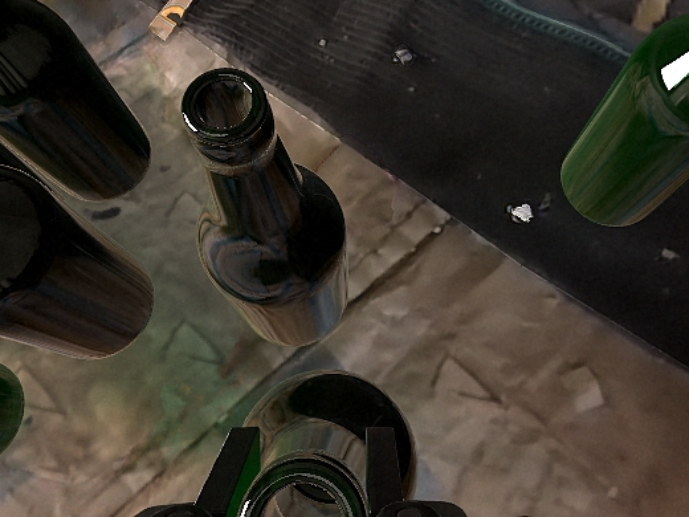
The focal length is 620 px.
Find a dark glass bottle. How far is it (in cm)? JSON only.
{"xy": [268, 263], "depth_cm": 26.2}
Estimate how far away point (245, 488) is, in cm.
13.4
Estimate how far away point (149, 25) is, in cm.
49.8
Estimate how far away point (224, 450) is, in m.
0.139
